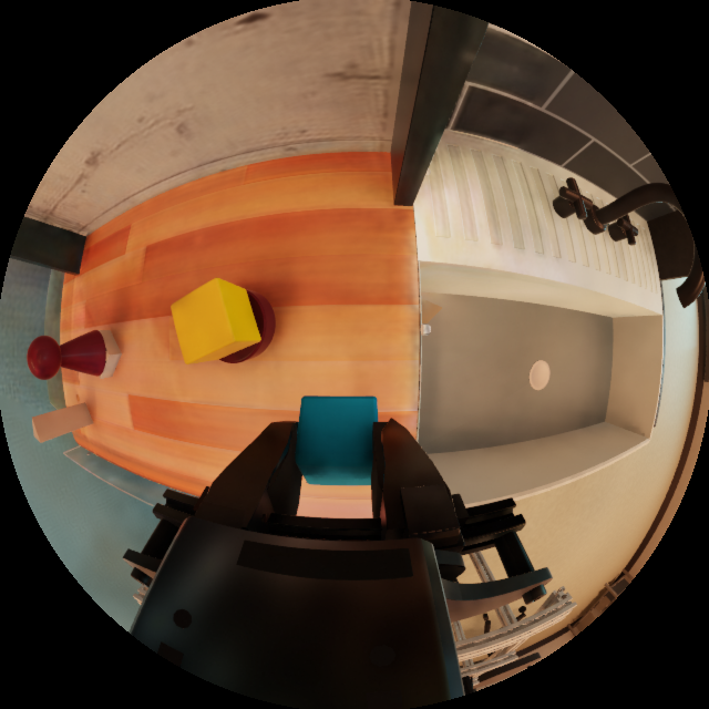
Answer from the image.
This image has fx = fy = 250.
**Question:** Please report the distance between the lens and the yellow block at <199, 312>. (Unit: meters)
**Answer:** 0.089 meters

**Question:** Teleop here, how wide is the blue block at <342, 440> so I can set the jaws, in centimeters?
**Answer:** 2.6 centimeters

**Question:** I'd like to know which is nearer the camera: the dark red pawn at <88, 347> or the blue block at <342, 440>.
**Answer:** the blue block

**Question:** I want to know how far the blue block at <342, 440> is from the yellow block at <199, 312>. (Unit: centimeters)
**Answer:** 7.8 centimeters

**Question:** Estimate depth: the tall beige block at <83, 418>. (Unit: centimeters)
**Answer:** 13.5 centimeters

